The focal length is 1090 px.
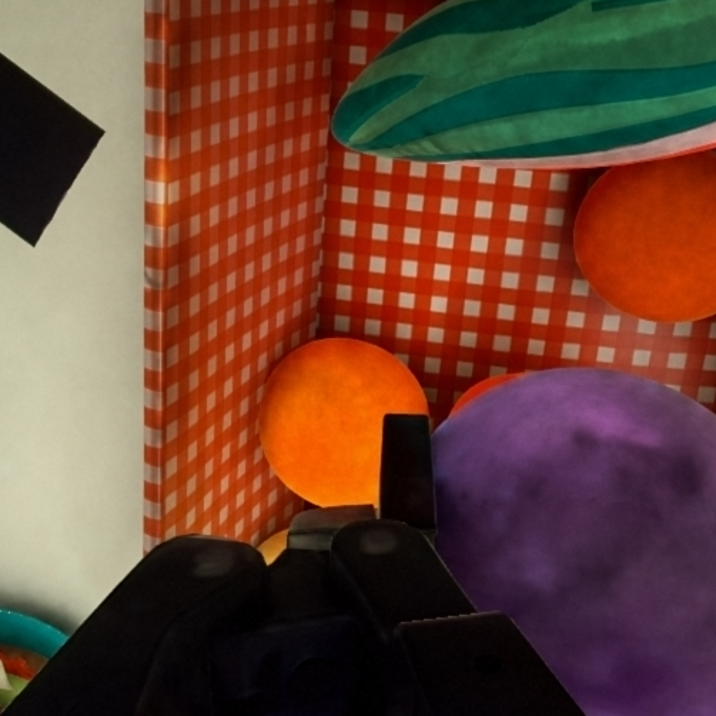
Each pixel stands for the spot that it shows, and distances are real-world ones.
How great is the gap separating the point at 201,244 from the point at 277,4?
0.227 feet

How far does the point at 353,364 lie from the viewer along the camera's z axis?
317 mm

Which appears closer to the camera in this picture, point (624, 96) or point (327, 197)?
point (624, 96)

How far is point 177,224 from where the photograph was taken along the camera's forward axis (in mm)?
258

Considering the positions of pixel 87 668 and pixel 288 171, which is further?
pixel 288 171

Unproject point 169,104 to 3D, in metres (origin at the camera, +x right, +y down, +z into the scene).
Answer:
(-0.042, -0.057, 0.243)

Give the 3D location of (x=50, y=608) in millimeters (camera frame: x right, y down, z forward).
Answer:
(-122, 99, 428)

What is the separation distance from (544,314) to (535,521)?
0.209 m

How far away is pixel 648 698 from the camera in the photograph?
13.7 centimetres

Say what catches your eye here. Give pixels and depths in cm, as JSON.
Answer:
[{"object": "green striped watermelon slice", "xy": [686, 26], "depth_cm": 21.0}, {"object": "plush tangerine", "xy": [708, 214], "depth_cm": 28.6}]

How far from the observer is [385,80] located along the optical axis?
0.785 feet

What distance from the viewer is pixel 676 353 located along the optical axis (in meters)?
0.338

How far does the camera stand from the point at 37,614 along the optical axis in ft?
1.411

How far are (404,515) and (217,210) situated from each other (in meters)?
0.159

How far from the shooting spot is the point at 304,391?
0.313 m

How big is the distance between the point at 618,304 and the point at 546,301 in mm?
34

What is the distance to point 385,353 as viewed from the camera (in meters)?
0.331

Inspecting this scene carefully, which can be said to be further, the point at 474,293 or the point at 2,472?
the point at 2,472
